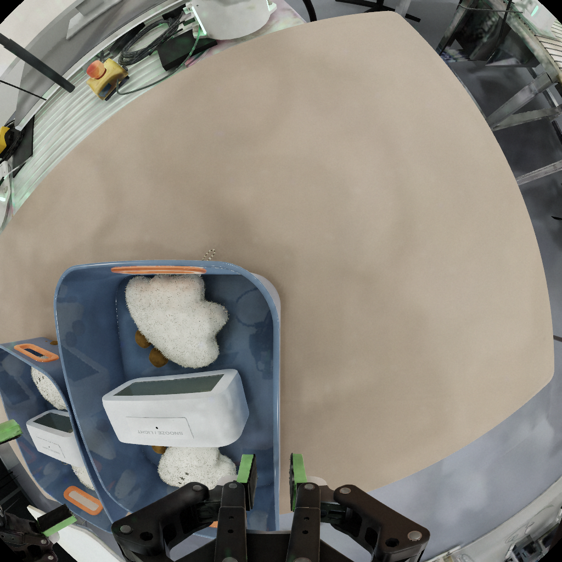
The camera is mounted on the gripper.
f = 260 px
Q: Camera-to-white digital clock @ (209, 394) range (mm)?
A: approximately 182 mm
Q: How far from the camera would you say pixel (404, 510) is (mm)?
A: approximately 1143 mm
Q: How far away does the white plush @ (178, 321) sit from the point where this was shot (mm)?
A: approximately 202 mm
Q: Seen from the camera, which is farther off, pixel (229, 383) or pixel (182, 167)?
A: pixel (182, 167)
Q: Checking: how far is pixel (245, 219) from my camera right now (mm)?
A: approximately 247 mm
Q: Find the real distance, not the image one, between the white digital clock @ (209, 394) and the white plush @ (178, 321). Give it in mm.
A: approximately 65 mm
